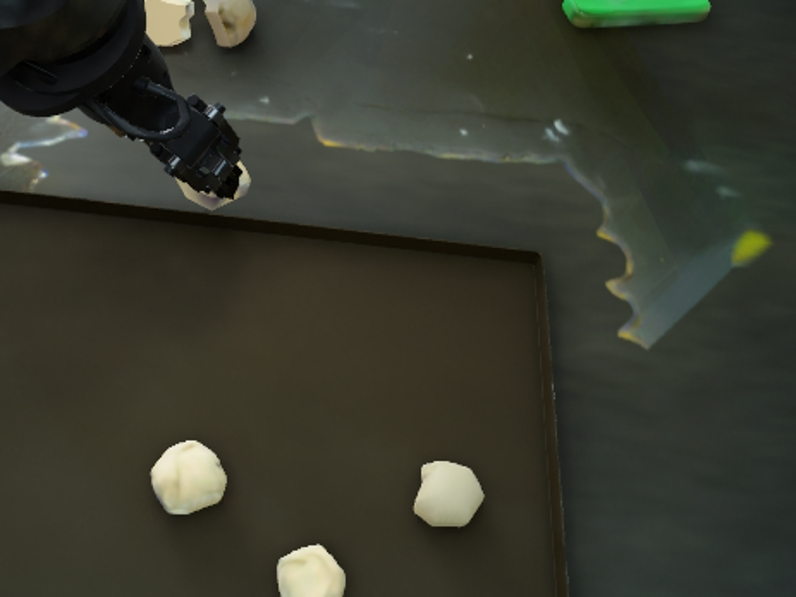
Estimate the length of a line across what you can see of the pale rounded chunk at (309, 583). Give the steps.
Physical size ≈ 3.6 cm
Opposite edges: (280, 594), (341, 571)
Size in pixels = √((341 − 280)² + (594 − 571)²) = 65 px
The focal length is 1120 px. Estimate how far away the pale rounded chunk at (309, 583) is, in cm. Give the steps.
Distance from the camera = focal length × physical size / size in pixels = 1120 × 3.6 / 65 = 62.0 cm
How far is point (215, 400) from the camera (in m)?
0.69
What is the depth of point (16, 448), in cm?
65.1
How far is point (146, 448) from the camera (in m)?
0.66
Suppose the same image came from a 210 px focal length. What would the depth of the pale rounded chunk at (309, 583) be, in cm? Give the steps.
Distance from the camera = focal length × physical size / size in pixels = 210 × 3.6 / 65 = 11.6 cm
